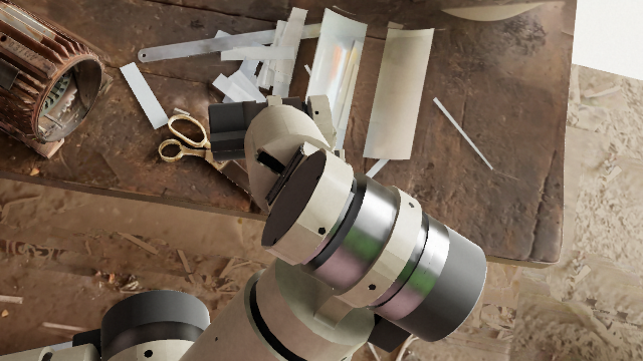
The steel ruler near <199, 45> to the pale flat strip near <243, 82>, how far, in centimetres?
Close to 9.5 centimeters.
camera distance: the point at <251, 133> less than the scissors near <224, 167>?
yes
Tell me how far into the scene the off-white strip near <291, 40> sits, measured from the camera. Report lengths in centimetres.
Roughly 113.1 centimeters.
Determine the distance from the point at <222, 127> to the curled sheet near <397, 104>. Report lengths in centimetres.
Roughly 48.6 centimeters in a straight line.
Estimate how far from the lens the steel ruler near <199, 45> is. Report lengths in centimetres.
The camera is 111.9 centimeters from the steel ruler near <199, 45>.
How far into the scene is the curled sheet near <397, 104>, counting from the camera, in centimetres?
I'd estimate 110.7 centimeters.
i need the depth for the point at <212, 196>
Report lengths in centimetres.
Roughly 104.8 centimeters.
